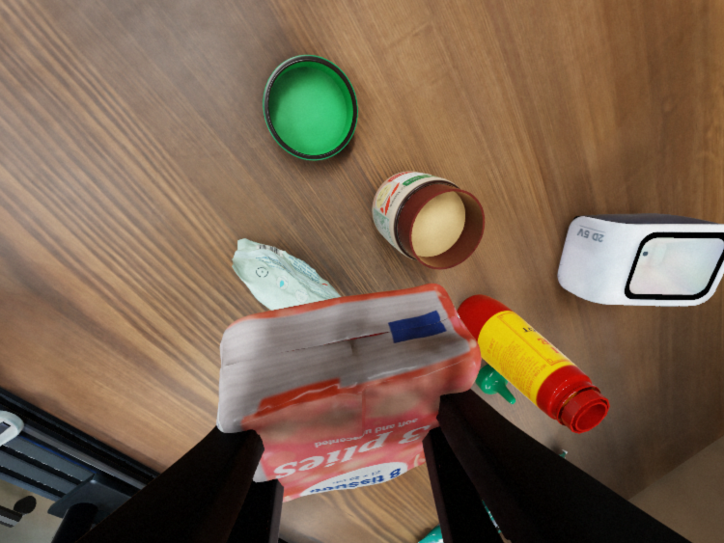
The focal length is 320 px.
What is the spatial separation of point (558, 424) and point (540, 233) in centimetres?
34.9

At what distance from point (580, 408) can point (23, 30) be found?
43.8 cm

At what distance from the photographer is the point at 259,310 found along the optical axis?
0.997 feet

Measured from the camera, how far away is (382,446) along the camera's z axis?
0.278 feet

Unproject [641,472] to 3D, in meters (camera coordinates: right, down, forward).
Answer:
(0.576, 0.415, 0.675)

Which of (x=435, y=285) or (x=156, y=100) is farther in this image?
(x=156, y=100)

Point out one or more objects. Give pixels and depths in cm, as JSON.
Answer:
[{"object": "pink tissue pack", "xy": [361, 397], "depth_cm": 6.4}, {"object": "jar", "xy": [442, 230], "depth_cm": 25.4}, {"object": "white electronic gadget", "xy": [649, 278], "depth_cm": 35.2}]

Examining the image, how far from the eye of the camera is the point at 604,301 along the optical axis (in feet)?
1.138

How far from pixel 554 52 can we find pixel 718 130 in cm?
25.4

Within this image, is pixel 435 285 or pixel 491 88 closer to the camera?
pixel 435 285

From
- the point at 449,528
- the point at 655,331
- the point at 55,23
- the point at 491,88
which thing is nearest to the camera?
the point at 449,528

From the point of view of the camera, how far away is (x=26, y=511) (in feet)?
3.647

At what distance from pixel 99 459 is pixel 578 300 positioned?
55.4 cm

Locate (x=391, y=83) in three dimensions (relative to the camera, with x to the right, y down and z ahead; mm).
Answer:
(23, -151, 259)

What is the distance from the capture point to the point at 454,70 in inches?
10.56

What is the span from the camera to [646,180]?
0.371 metres

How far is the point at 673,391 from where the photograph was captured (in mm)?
578

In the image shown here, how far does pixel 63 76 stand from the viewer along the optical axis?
0.205m
